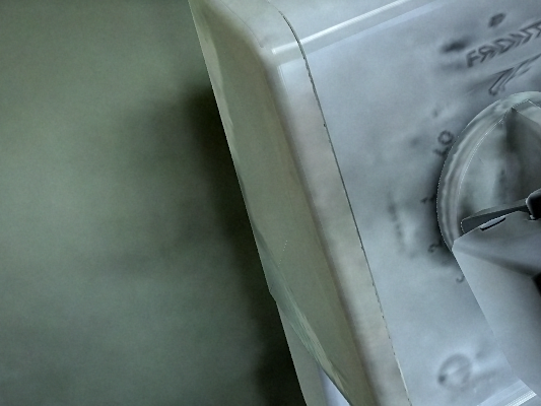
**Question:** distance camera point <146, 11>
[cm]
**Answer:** ~27.1 cm

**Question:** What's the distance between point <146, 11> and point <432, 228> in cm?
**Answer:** ~15.5 cm

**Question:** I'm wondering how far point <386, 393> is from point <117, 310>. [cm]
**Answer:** ~20.0 cm

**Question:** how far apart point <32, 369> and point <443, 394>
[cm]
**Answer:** ~23.5 cm

